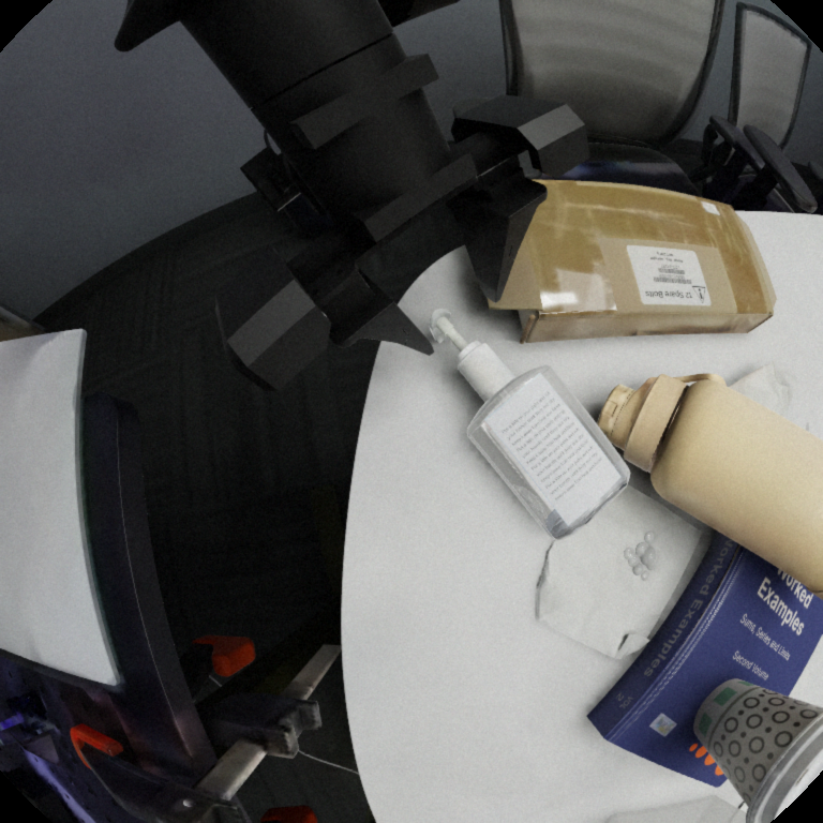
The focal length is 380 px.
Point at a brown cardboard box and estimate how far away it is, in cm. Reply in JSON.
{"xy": [597, 234], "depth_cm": 24.3}
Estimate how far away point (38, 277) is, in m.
1.028
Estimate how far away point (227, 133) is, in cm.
90.6
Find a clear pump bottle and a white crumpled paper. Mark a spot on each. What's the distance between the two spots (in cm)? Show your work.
Clear pump bottle: at (563, 463), depth ~ 22.0 cm
White crumpled paper: at (603, 565), depth ~ 23.8 cm
Difference across the image ~ 9.5 cm
Depth difference = 23.8 - 22.0 = 1.8 cm
Distance = sqrt(difference across the image**2 + depth difference**2) = sqrt(9.5**2 + 1.8**2) = 9.7 cm
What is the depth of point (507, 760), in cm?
20.4
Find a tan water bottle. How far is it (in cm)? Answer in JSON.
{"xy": [735, 459], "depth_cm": 15.9}
